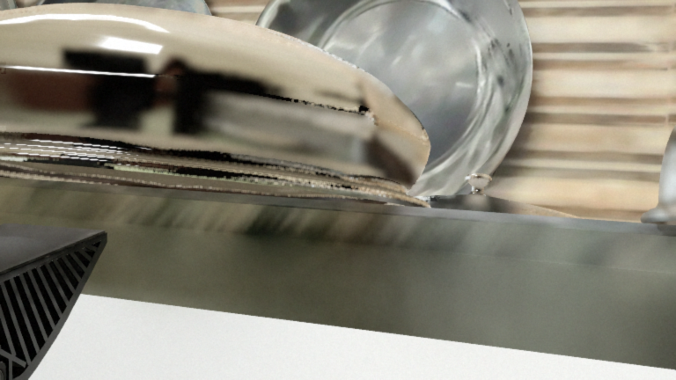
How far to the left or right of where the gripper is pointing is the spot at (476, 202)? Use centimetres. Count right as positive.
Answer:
11.1
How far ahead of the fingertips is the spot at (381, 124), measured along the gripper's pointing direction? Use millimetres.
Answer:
29
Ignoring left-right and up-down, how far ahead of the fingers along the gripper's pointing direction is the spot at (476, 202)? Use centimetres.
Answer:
27.9
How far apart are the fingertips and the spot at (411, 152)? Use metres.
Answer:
0.100
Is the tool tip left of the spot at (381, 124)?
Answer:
Yes.
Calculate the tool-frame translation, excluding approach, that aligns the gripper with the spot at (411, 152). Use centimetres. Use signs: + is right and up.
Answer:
[8.2, -2.1]
